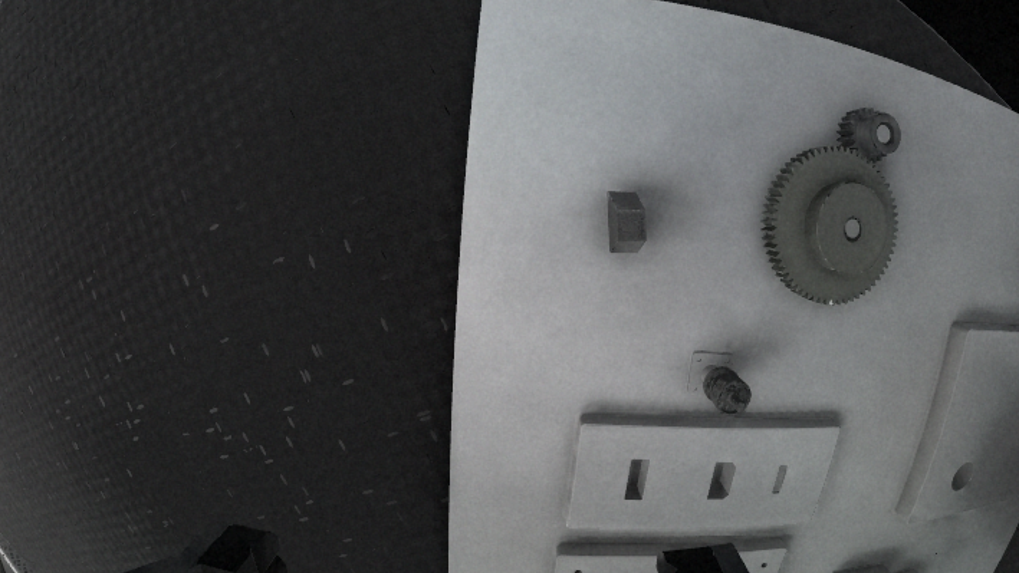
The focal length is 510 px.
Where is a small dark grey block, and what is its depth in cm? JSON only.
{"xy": [634, 236], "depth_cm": 15.7}
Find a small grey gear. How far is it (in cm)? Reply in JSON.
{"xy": [865, 142], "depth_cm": 16.3}
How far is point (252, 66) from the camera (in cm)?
17.6
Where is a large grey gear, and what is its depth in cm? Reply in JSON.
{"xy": [807, 259], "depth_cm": 17.6}
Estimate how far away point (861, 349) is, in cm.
19.3
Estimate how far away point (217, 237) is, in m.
0.188
